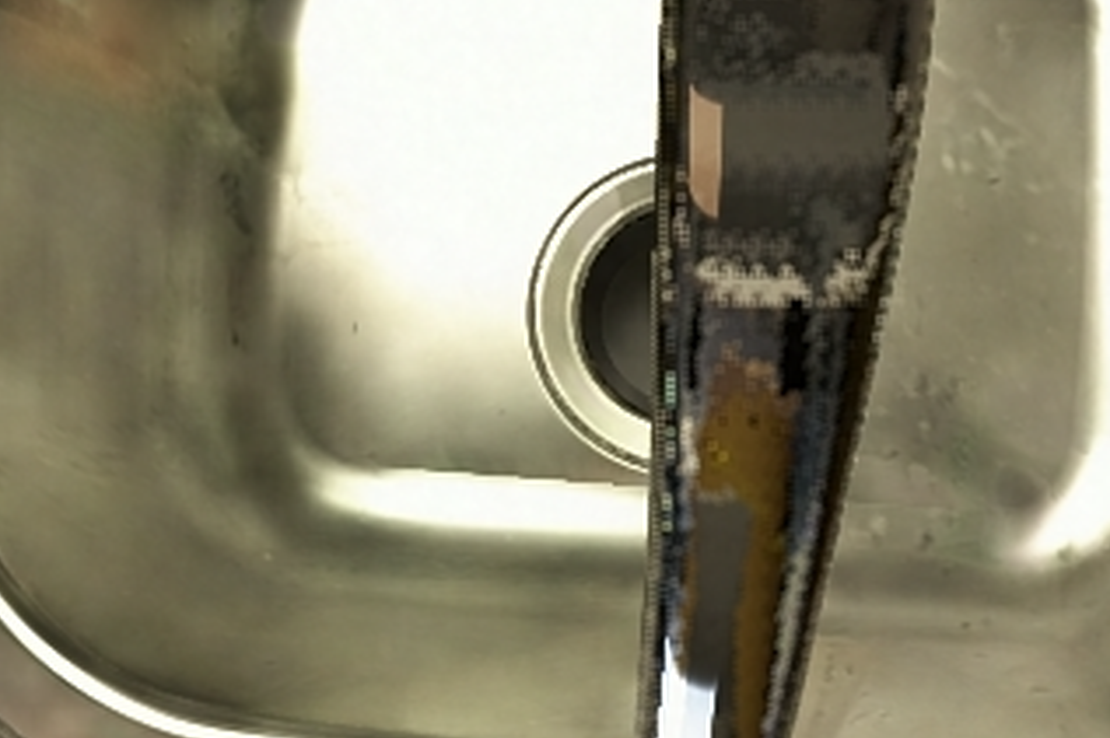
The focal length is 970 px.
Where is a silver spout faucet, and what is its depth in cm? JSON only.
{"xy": [737, 494], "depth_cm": 10.7}
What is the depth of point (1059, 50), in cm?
33.5
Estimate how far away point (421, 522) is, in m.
0.35
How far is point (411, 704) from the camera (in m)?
0.23
